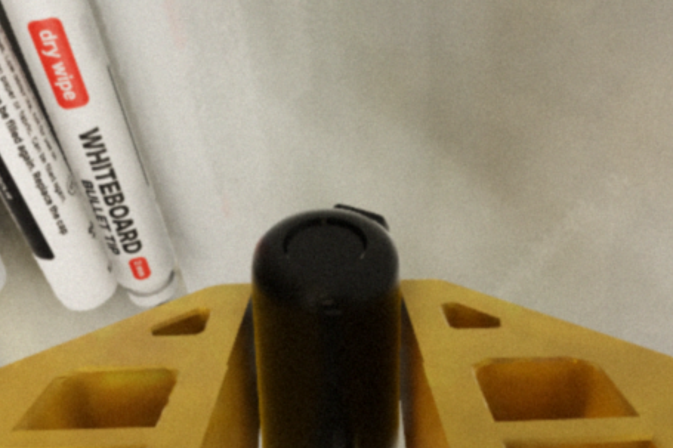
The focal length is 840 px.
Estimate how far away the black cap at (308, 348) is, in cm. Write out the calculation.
True span ≈ 1.5 cm
Edges: (256, 348), (398, 348)
Span in pixels = 398 - 256 = 142 px
Distance from the camera = focal length · true span / span in pixels = 840 · 1.5 / 142 = 8.9 cm
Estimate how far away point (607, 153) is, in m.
0.093
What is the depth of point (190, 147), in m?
0.181
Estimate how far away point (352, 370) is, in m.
0.083
